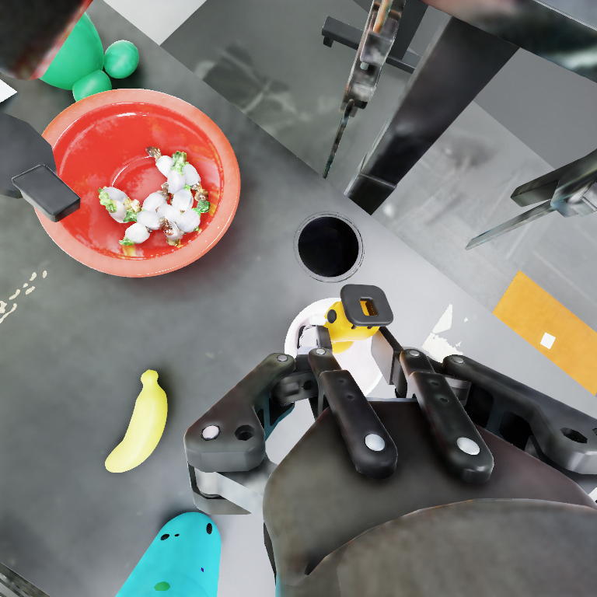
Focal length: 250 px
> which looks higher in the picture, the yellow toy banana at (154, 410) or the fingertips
In the picture, the fingertips appear higher than the yellow toy banana at (154, 410).
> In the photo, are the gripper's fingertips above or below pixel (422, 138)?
The gripper's fingertips appear below pixel (422, 138) in the photo.
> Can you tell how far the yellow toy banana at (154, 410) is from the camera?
The depth is 234 mm.
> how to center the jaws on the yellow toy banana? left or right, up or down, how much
Move the gripper 167 mm to the left and 92 mm down.
